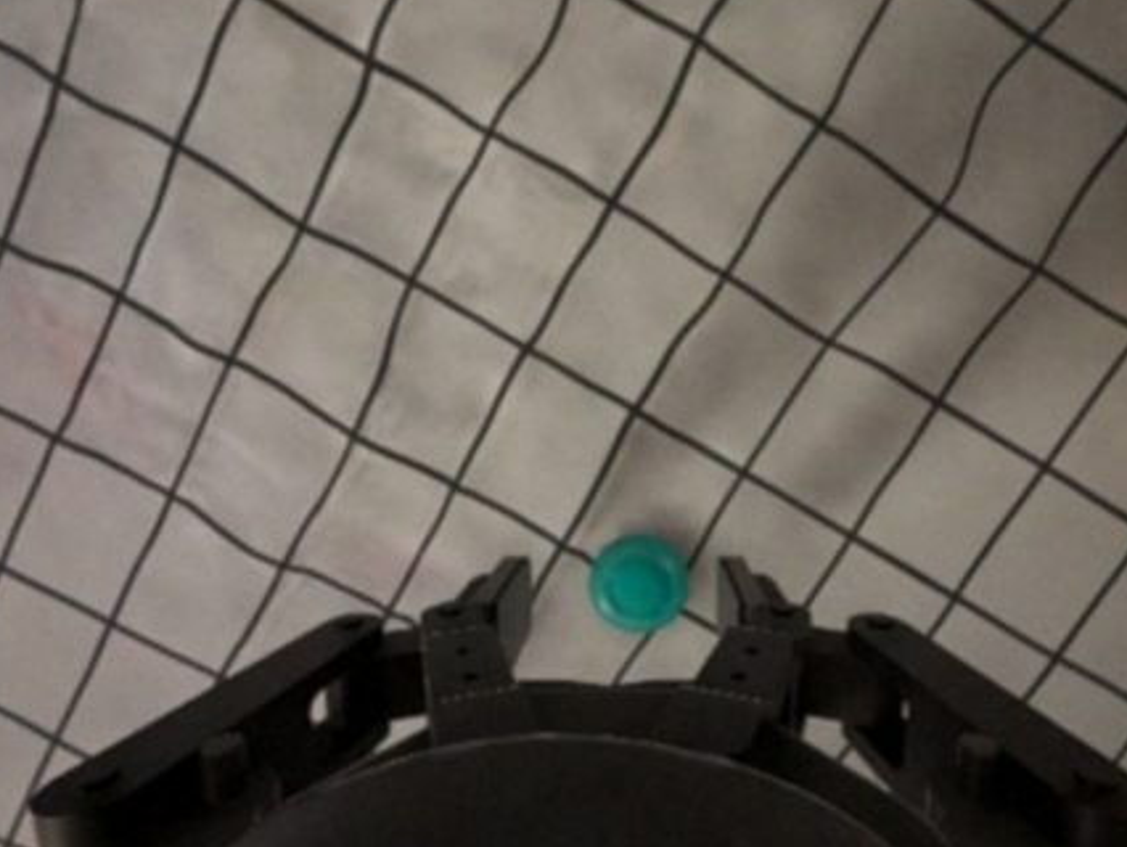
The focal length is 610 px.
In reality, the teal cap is 30mm wide.
